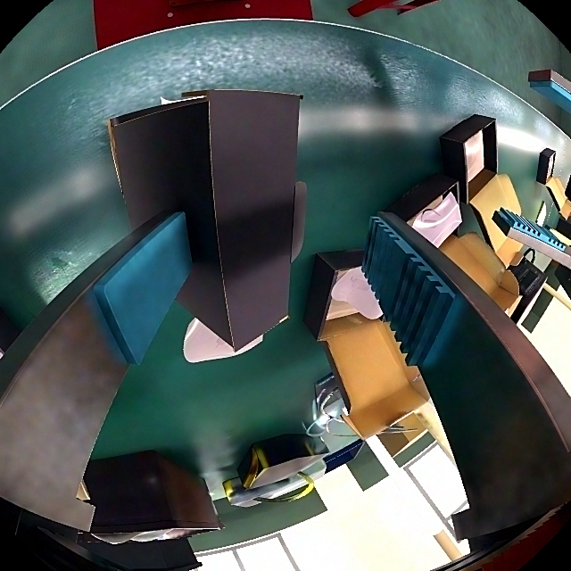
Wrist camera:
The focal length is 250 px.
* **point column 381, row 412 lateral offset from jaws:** 106 mm to the right.
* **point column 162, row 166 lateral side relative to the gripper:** Left.
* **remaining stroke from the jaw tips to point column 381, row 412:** 45 mm.
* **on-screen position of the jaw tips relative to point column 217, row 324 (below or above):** Above.
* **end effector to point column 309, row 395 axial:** 172 mm.
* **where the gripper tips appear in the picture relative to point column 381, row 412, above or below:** Above.
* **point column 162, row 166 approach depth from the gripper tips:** 9 mm.
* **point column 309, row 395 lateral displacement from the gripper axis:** 47 mm to the right.
